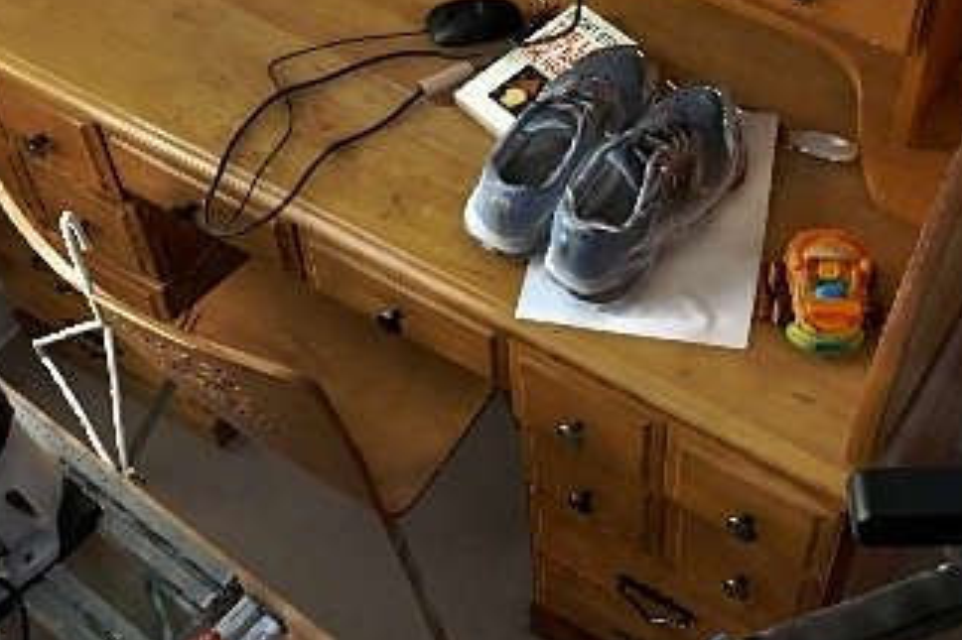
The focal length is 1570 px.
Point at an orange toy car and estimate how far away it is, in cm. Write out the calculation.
Position in the image: (826, 299)
Edges: (827, 229), (827, 353)
Size in pixels = 353 − 229 = 124 px
Actual size ≈ 11.6 cm
Depth = focal length × actual size / size in pixels = 1570 × 11.6 / 124 = 146.9 cm
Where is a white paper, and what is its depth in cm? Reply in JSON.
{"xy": [686, 272], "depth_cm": 147.8}
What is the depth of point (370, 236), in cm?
150.9
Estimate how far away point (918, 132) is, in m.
1.555
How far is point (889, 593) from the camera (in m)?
0.882
